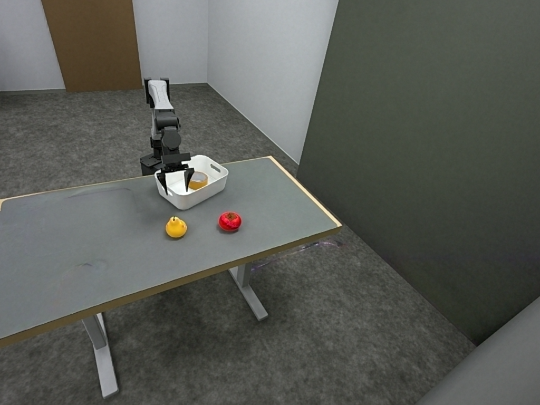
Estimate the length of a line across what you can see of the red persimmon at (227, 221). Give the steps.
True size ~ 9.0 cm
Opposite edges: (218, 221), (241, 221)
Size in pixels = 241 - 218 = 23 px
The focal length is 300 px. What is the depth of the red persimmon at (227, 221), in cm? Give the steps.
Distance = focal length * true size / size in pixels = 300 * 9.0 / 23 = 117.4 cm
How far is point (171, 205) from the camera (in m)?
1.26
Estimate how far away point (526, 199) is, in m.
1.43
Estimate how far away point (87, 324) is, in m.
1.32
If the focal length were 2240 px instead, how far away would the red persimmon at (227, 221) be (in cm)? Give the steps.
Distance = focal length * true size / size in pixels = 2240 * 9.0 / 23 = 876.5 cm
